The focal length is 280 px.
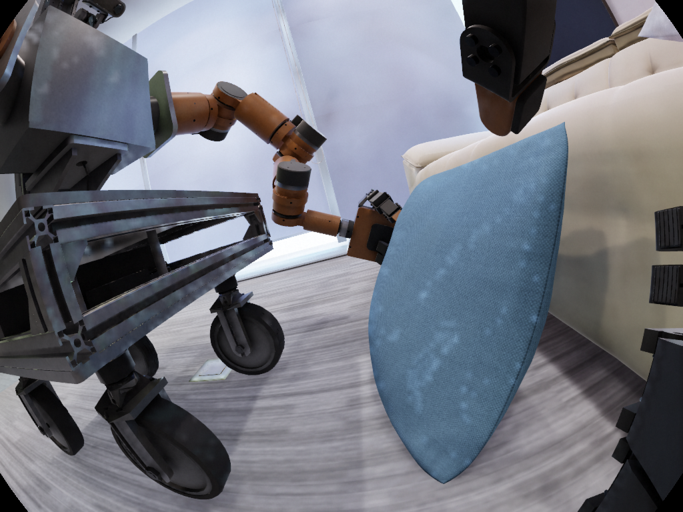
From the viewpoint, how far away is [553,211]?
0.668ft

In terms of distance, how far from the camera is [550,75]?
86.9 cm

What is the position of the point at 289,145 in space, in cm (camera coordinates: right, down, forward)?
(-15.4, -33.0, 77.5)

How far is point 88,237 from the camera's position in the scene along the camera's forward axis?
0.509 ft

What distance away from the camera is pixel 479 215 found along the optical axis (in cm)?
28.0

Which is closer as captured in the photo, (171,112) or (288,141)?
(171,112)

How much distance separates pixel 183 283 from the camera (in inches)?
11.36

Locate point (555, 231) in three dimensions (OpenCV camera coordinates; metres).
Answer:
(0.202, -0.023, 0.208)

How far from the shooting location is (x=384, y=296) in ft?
1.363

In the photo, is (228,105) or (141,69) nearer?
(141,69)

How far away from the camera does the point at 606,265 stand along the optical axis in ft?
0.763

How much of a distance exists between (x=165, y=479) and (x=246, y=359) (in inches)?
14.19

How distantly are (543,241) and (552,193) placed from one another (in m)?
0.045

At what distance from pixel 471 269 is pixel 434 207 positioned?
0.131 meters

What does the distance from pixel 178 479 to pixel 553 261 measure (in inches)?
20.12

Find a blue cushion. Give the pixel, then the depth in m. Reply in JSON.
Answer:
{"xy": [500, 224], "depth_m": 0.249}

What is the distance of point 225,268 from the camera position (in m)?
0.386

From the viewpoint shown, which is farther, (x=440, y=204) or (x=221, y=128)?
(x=221, y=128)
